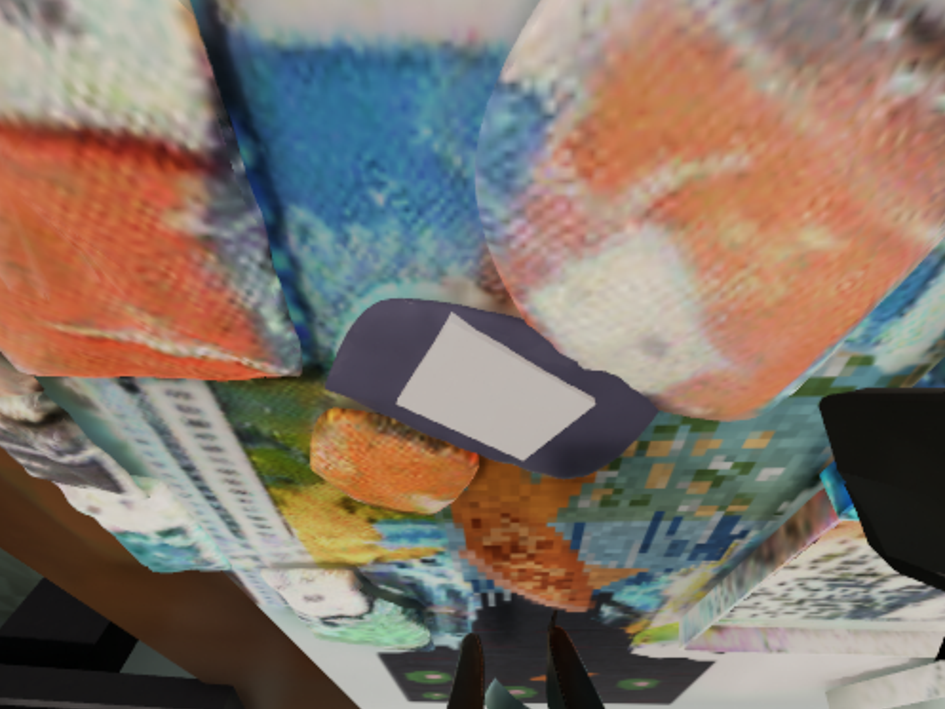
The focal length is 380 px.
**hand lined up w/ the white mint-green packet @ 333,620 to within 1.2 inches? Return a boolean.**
False

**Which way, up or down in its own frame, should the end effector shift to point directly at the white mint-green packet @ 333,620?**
In the gripper's own frame, pointing straight at the white mint-green packet @ 333,620 requires the gripper to move down.

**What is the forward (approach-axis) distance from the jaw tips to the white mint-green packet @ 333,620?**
The gripper's remaining advance to be level with the white mint-green packet @ 333,620 is 0.9 inches.

